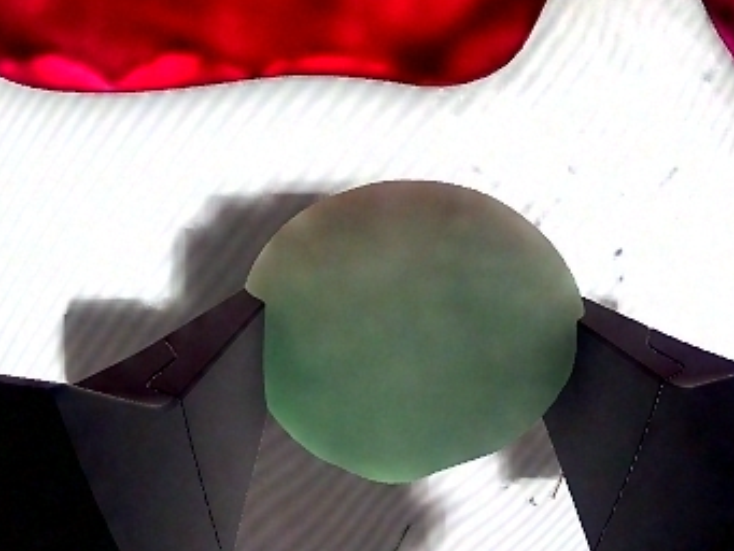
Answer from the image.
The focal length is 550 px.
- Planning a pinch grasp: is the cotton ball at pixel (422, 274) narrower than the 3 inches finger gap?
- yes
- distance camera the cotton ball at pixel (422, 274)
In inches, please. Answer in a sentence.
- It's about 3.2 inches away.
